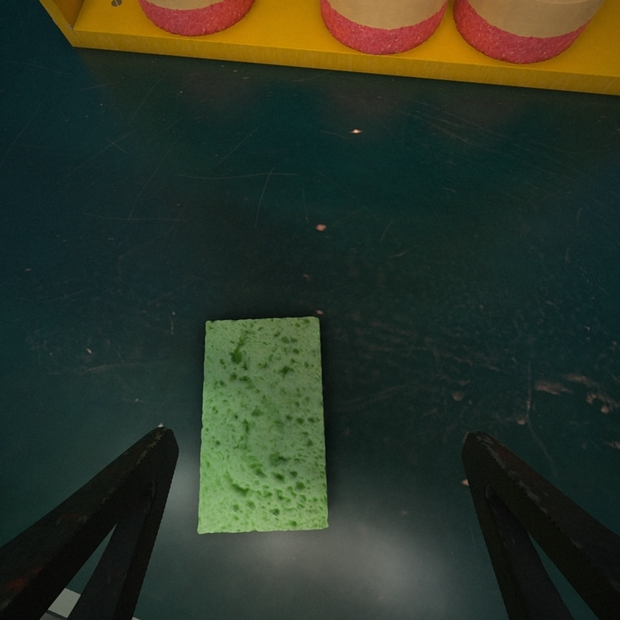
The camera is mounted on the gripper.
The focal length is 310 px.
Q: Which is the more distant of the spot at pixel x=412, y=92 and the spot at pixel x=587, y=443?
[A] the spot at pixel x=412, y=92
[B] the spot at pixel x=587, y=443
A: A
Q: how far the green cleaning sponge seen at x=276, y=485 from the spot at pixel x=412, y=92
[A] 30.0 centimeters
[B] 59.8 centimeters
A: A
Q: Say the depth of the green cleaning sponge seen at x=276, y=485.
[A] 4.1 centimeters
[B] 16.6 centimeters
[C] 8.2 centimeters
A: B
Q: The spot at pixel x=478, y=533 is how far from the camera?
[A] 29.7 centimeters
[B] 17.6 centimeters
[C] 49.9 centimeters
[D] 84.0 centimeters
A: B
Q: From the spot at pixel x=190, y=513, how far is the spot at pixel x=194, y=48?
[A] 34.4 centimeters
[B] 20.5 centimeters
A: A
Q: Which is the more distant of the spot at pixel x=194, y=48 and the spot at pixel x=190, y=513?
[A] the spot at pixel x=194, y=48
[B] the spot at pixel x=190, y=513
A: A
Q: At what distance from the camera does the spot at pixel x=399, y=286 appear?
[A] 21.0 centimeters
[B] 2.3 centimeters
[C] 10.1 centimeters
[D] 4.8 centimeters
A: A
